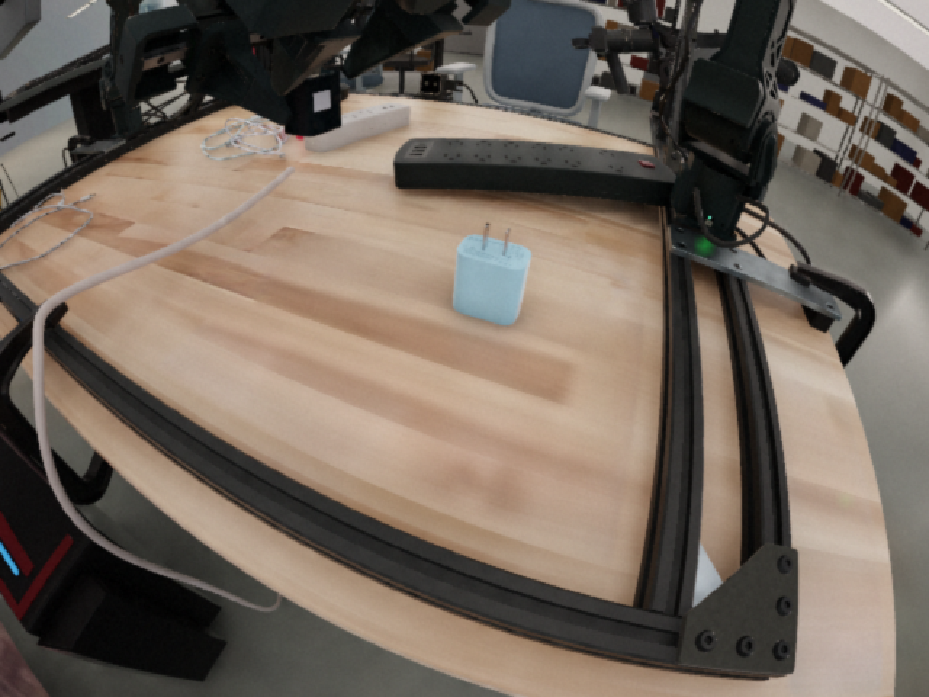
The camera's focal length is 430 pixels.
<question>Determine whether the light blue usb charger plug @ (501, 272) is narrower than 60 mm.</question>
<answer>Yes</answer>
<question>Of the large black power strip @ (590, 182) and the light blue usb charger plug @ (501, 272), which has the smaller depth?</question>
<answer>Measured from the camera, the closer of the large black power strip @ (590, 182) and the light blue usb charger plug @ (501, 272) is the light blue usb charger plug.</answer>
<question>Give me the depth of the white power strip @ (366, 128).</question>
<answer>Measured from the camera, the white power strip @ (366, 128) is 511 mm away.</answer>
